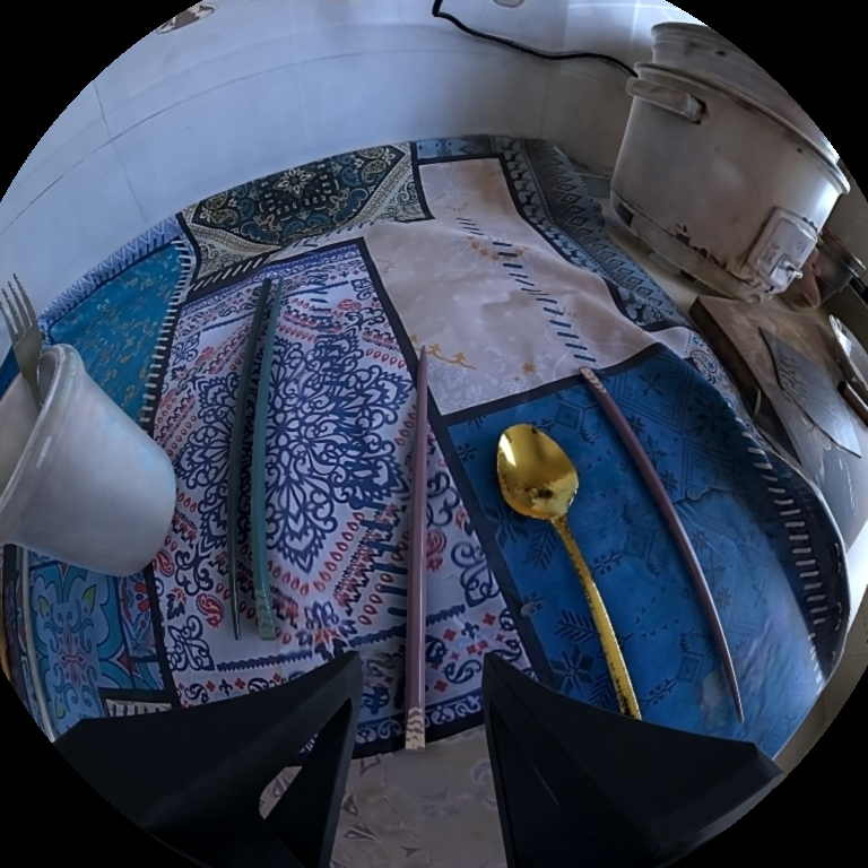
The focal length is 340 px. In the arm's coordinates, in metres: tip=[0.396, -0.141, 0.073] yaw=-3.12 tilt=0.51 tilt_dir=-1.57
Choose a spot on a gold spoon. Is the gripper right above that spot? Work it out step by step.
Gold spoon: pixel (539, 483)
Where the gripper would land: (424, 652)
Gap right in the picture ≈ 0.055 m
Gap up in the picture ≈ 0.075 m
Picture right, in the arm's axes = (cos(yaw), sin(yaw)) = (cos(-3.12), sin(-3.12)) = (-1.000, -0.022)
Picture up, in the arm's axes = (-sin(yaw), cos(yaw)) = (0.022, -1.000)
Move = gap right × picture right + gap up × picture up = 0.055 × (-1.000, -0.022) + 0.075 × (0.022, -1.000) = (-0.053, -0.076) m
New position = tip + move = (0.396, -0.141) + (-0.053, -0.076) = (0.343, -0.217) m
Length of the move = √((-0.053)² + (-0.076)²) = 0.093 m
Lined up (within 0.02 m)? 0.093 ≥ 0.02, so no
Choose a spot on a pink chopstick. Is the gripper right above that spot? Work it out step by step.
Pink chopstick: pixel (421, 465)
Where the gripper would land: (424, 652)
Gap right in the picture ≈ -0.001 m
Gap up in the picture ≈ 0.083 m
Picture right, in the arm's axes = (cos(yaw), sin(yaw)) = (cos(-3.12), sin(-3.12)) = (-1.000, -0.022)
Picture up, in the arm's axes = (-sin(yaw), cos(yaw)) = (0.022, -1.000)
Move = gap right × picture right + gap up × picture up = -0.001 × (-1.000, -0.022) + 0.083 × (0.022, -1.000) = (0.003, -0.083) m
New position = tip + move = (0.396, -0.141) + (0.003, -0.083) = (0.399, -0.224) m
Length of the move = √(0.003² + (-0.083)²) = 0.083 m
Lined up (within 0.02 m)? 0.083 ≥ 0.02, so no
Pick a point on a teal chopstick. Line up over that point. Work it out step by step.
Teal chopstick: pixel (265, 610)
Where the gripper would land: (424, 652)
Gap right in the picture ≈ -0.068 m
Gap up in the picture ≈ 0.012 m
Picture right, in the arm's axes = (cos(yaw), sin(yaw)) = (cos(-3.12), sin(-3.12)) = (-1.000, -0.022)
Picture up, in the arm's axes = (-sin(yaw), cos(yaw)) = (0.022, -1.000)
Move = gap right × picture right + gap up × picture up = -0.068 × (-1.000, -0.022) + 0.012 × (0.022, -1.000) = (0.068, -0.011) m
New position = tip + move = (0.396, -0.141) + (0.068, -0.011) = (0.464, -0.152) m
Length of the move = √(0.068² + (-0.011)²) = 0.069 m
Lined up to begin with (within 0.02 m)? 0.069 ≥ 0.02, so no
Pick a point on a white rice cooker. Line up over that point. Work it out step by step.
White rice cooker: pixel (701, 214)
Where the gripper would land: (424, 652)
Gap right in the picture ≈ 0.244 m
Gap up in the picture ≈ 0.284 m
Picture right, in the arm's axes = (cos(yaw), sin(yaw)) = (cos(-3.12), sin(-3.12)) = (-1.000, -0.022)
Picture up, in the arm's axes = (-sin(yaw), cos(yaw)) = (0.022, -1.000)
Move = gap right × picture right + gap up × picture up = 0.244 × (-1.000, -0.022) + 0.284 × (0.022, -1.000) = (-0.238, -0.289) m
New position = tip + move = (0.396, -0.141) + (-0.238, -0.289) = (0.158, -0.430) m
Length of the move = √((-0.238)² + (-0.289)²) = 0.374 m
Lined up to begin with (within 0.02 m)? 0.374 ≥ 0.02, so no
